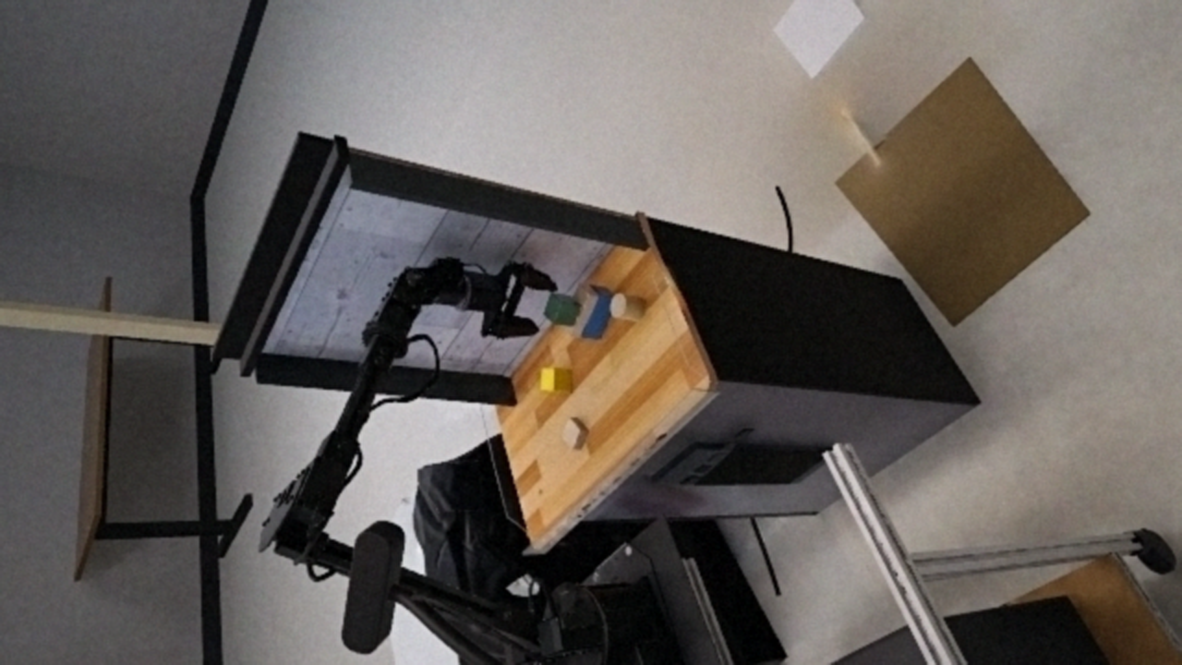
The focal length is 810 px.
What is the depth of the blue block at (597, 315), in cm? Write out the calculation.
Actual size ~ 6.7 cm
Endpoints: (594, 339), (602, 286)
Size in pixels = sqrt((602 - 594)**2 + (339 - 286)**2) = 54 px
Depth = focal length * actual size / size in pixels = 810 * 6.7 / 54 = 100.5 cm
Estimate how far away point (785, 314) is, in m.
1.02
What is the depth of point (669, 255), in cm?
96.2
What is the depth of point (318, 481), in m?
0.67
